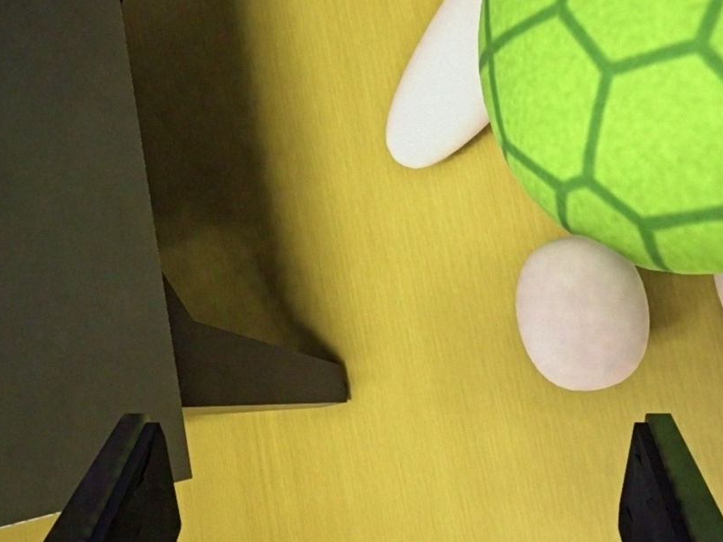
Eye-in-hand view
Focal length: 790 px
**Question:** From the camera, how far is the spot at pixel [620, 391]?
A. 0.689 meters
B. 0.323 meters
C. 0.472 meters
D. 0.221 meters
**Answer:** B.

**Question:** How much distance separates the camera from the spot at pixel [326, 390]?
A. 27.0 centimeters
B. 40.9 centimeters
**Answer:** B.

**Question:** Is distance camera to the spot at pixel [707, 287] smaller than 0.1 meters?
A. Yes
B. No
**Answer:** B.

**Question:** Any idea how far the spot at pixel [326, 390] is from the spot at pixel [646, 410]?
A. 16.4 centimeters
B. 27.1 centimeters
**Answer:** A.

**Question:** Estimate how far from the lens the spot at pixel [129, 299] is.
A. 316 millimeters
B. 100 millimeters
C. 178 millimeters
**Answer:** A.

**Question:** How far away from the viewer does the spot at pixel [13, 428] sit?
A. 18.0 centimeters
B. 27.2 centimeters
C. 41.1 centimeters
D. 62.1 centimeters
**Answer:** B.

